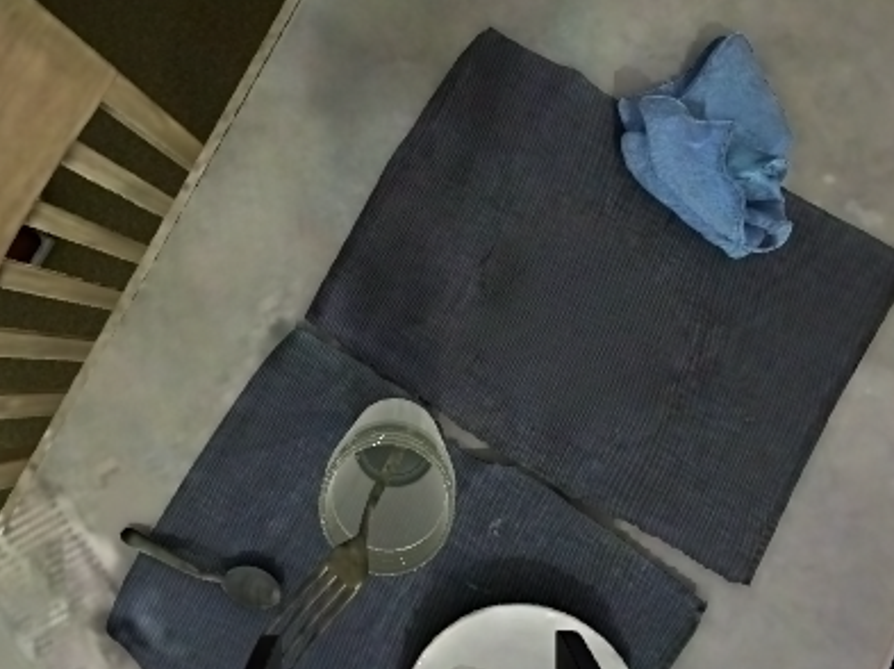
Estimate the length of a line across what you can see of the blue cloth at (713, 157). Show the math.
Real size ≈ 12.8 cm
Edge pixels: (646, 191), (787, 122)
Size in pixels = √((787 − 646)² + (191 − 122)²) = 157 px
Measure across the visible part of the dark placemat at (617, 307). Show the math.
Real size ≈ 45.3 cm
Edge pixels: (380, 176), (825, 423)
Size in pixels = √((825 − 380)² + (423 − 176)²) = 509 px
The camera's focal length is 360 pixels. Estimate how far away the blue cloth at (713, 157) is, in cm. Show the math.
Depth = focal length × real size / size in pixels = 360 × 12.8 / 157 = 29.4 cm
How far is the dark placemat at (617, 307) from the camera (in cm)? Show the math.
Depth = focal length × real size / size in pixels = 360 × 45.3 / 509 = 32.0 cm
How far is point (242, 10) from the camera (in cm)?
115.7
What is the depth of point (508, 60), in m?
0.339
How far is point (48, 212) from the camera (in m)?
0.326
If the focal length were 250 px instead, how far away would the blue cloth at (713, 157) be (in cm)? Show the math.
Depth = focal length × real size / size in pixels = 250 × 12.8 / 157 = 20.4 cm
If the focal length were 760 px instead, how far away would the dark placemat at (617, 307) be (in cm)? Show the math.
Depth = focal length × real size / size in pixels = 760 × 45.3 / 509 = 67.6 cm
